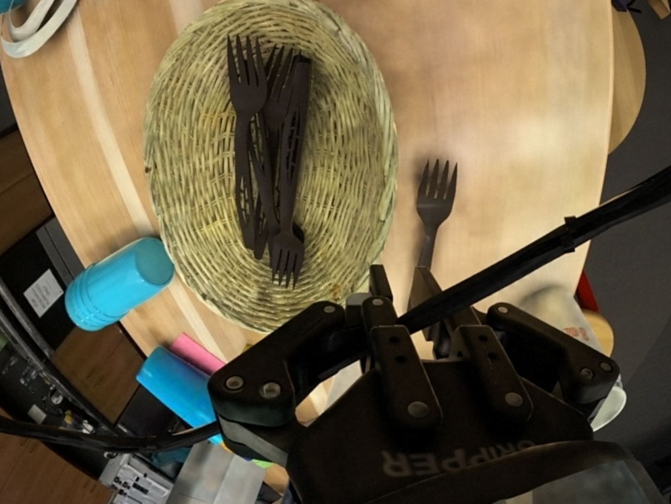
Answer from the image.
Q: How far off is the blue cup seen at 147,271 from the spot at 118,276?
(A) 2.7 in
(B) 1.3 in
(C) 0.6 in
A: B
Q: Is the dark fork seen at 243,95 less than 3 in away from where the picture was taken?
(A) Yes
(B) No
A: B
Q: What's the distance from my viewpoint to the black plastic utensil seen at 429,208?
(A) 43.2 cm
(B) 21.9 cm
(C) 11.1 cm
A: B
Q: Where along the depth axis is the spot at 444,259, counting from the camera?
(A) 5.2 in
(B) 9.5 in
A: B
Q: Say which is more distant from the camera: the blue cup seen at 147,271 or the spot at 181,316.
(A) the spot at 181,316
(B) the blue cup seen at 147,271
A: A
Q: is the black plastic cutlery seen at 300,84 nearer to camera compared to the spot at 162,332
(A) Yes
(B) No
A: A
